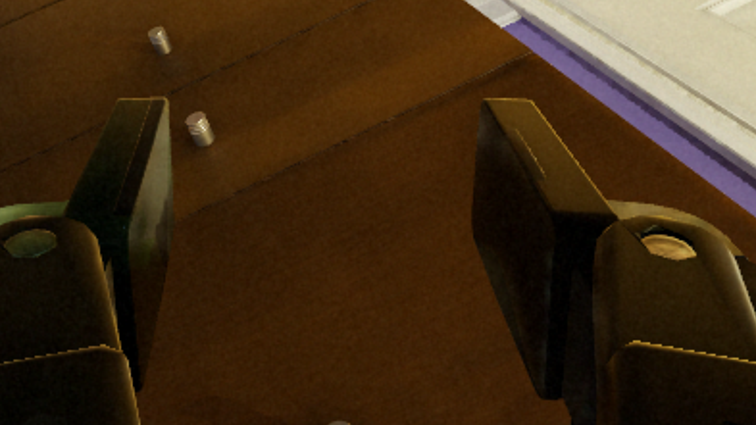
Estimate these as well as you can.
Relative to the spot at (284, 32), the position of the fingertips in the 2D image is lower.
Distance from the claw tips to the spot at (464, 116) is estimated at 32.1cm.
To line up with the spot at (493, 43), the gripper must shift right.
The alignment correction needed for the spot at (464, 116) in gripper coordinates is 8.4cm right and 11.5cm down.
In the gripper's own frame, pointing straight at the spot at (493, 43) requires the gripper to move down.
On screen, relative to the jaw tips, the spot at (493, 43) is higher.
